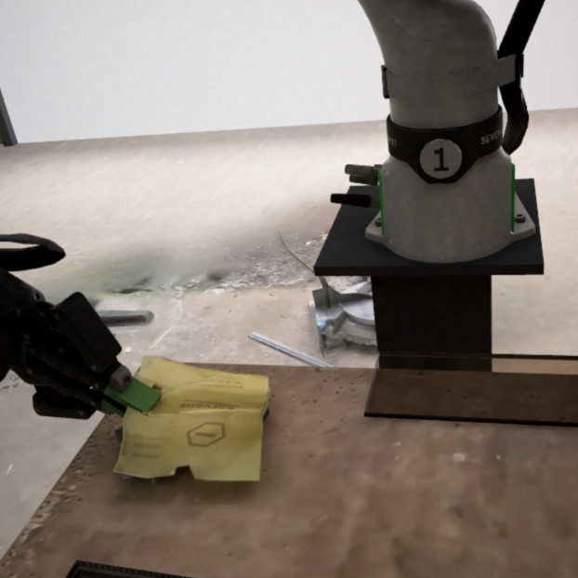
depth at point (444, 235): 30 in
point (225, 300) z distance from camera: 95 in
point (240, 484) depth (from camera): 21 in
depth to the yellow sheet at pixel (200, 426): 22 in
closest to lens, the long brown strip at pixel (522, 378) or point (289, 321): the long brown strip at pixel (522, 378)
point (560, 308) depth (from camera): 83 in
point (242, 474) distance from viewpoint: 20 in
